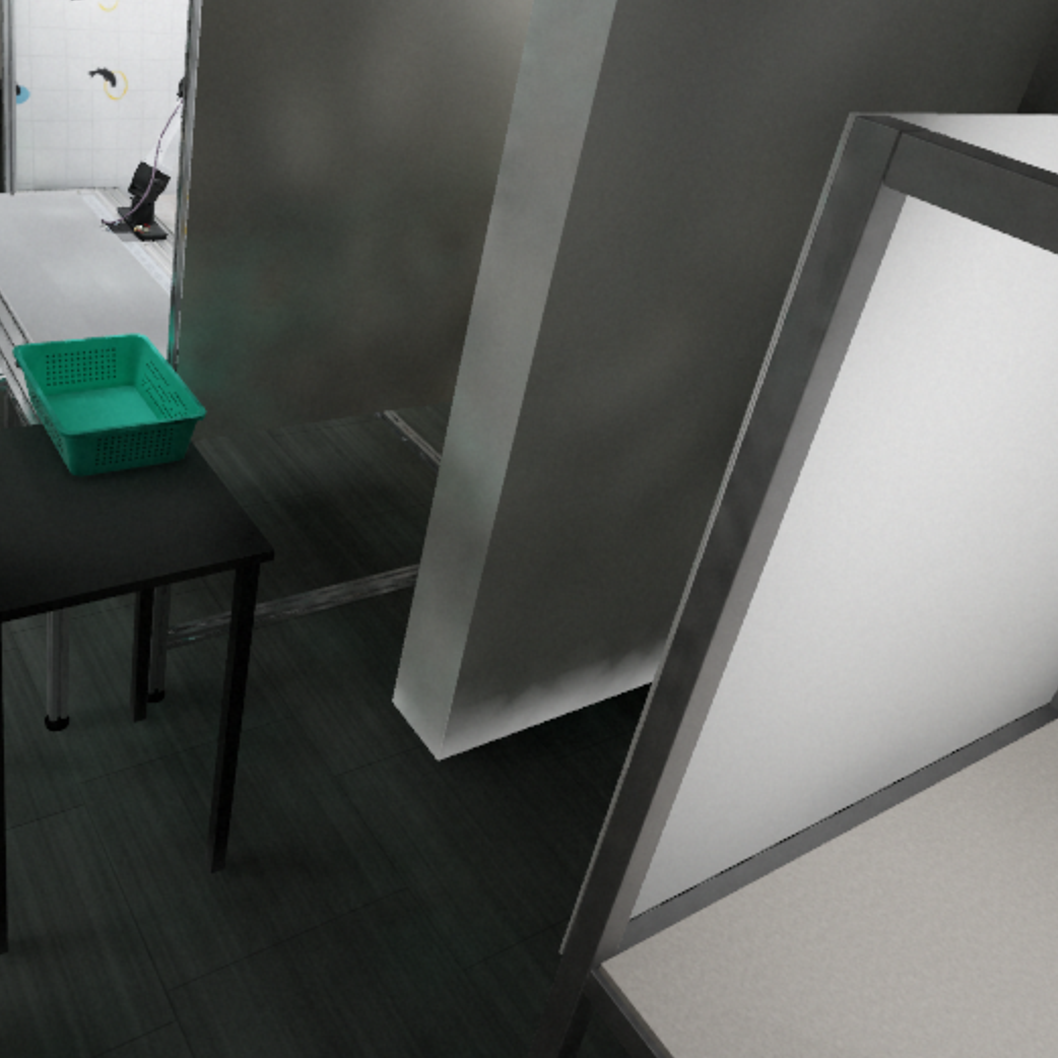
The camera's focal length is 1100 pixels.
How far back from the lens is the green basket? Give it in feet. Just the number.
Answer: 6.9
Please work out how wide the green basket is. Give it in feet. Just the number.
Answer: 0.9
